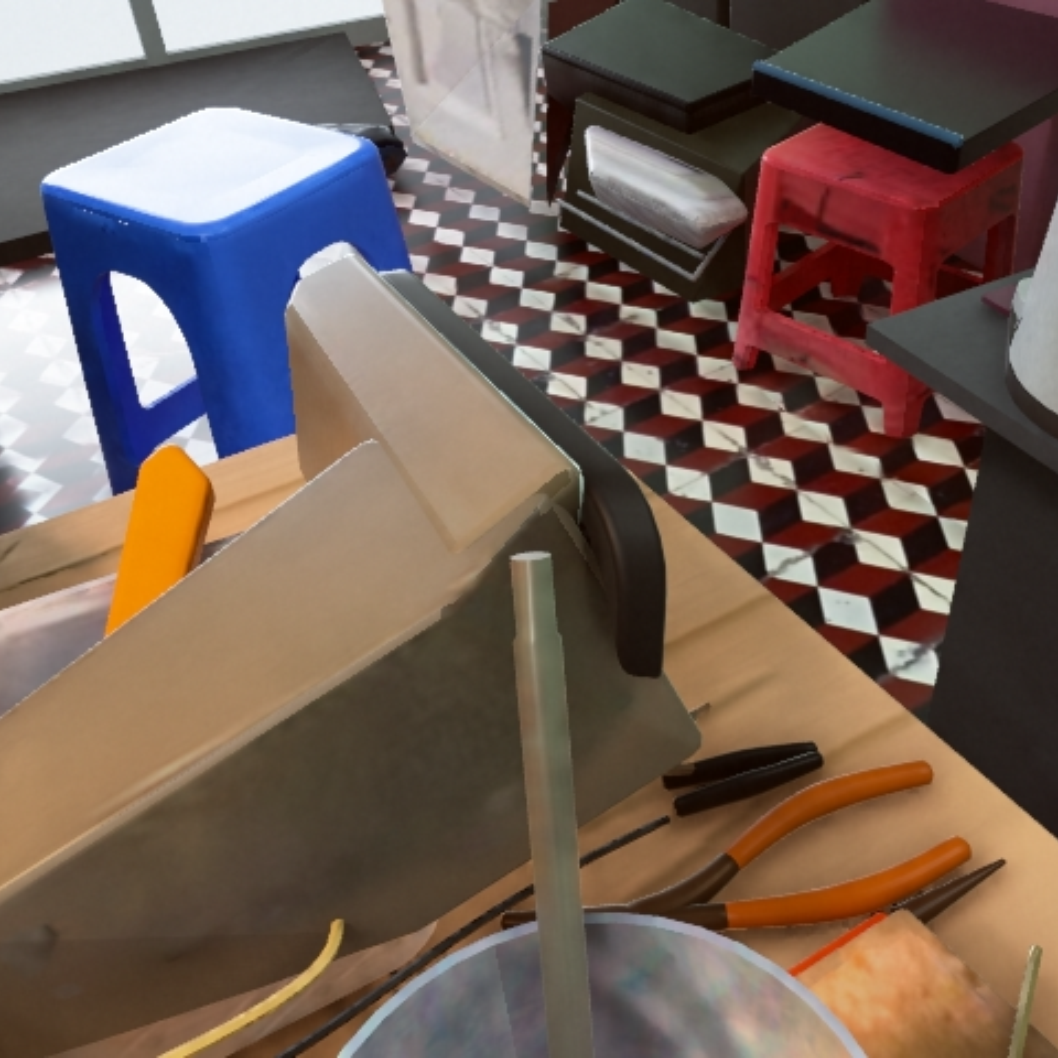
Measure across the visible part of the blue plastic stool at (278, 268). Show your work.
Real size: about 38.4 cm
Endpoints: (71, 328), (403, 233)
Apparent size = sqrt((403 - 71)^2 + (328 - 233)^2) = 345 px
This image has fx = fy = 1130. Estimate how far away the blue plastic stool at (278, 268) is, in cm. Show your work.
Distance from the camera = focal length * real size / apparent size = 1130 * 38.4 / 345 = 125.8 cm
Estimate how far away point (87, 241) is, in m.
1.188
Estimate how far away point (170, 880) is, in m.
0.222
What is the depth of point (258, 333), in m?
1.171
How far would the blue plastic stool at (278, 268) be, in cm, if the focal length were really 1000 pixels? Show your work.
Distance from the camera = focal length * real size / apparent size = 1000 * 38.4 / 345 = 111.3 cm
